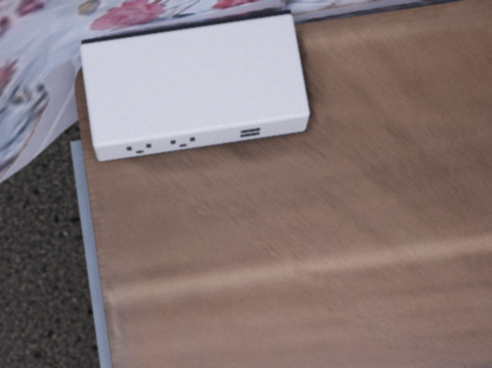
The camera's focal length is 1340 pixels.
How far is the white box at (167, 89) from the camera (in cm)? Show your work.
True span ≈ 14.1 cm
Edge pixels: (86, 101), (301, 70)
Apparent span = √((301 − 86)² + (101 − 70)²) = 217 px
Distance = focal length × true span / apparent span = 1340 × 14.1 / 217 = 87.1 cm
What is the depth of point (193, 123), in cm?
86.0
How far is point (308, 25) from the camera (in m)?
0.921
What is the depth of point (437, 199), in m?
0.892
